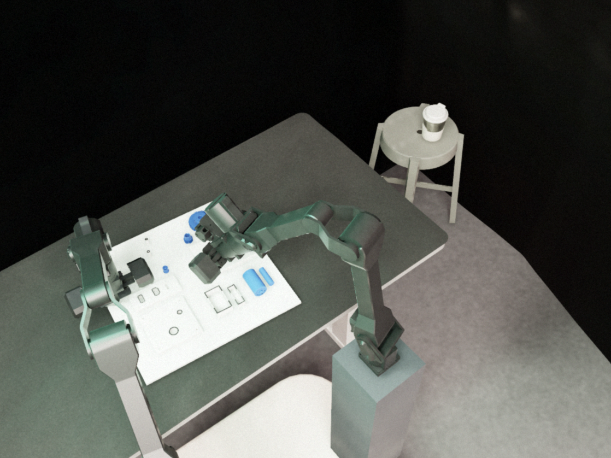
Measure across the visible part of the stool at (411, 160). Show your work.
Real size ≈ 34.3 cm
Edge pixels: (370, 156), (461, 165)
Size in pixels = √((461 - 370)² + (165 - 156)²) = 91 px
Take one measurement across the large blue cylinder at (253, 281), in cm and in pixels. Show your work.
Real size ≈ 6.7 cm
Edge pixels: (246, 270), (262, 294)
Size in pixels = √((262 - 246)² + (294 - 270)²) = 29 px
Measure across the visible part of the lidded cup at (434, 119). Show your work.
Real size ≈ 13.1 cm
Edge pixels: (434, 141), (435, 104)
Size in pixels = √((435 - 434)² + (141 - 104)²) = 37 px
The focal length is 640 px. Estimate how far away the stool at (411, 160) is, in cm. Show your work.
Distance = focal length · real size / size in pixels = 640 · 34.3 / 91 = 241.2 cm
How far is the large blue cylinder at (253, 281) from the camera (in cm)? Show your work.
Distance = focal length · real size / size in pixels = 640 · 6.7 / 29 = 147.9 cm
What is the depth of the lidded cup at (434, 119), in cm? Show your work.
Distance = focal length · real size / size in pixels = 640 · 13.1 / 37 = 226.6 cm
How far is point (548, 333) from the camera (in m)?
2.34
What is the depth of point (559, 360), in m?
2.27
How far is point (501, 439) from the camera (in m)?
2.12
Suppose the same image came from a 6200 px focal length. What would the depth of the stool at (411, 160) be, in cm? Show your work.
Distance = focal length · real size / size in pixels = 6200 · 34.3 / 91 = 2336.9 cm
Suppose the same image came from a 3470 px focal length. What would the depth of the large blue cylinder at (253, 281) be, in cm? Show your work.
Distance = focal length · real size / size in pixels = 3470 · 6.7 / 29 = 801.7 cm
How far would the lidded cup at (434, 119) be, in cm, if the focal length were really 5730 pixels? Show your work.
Distance = focal length · real size / size in pixels = 5730 · 13.1 / 37 = 2028.7 cm
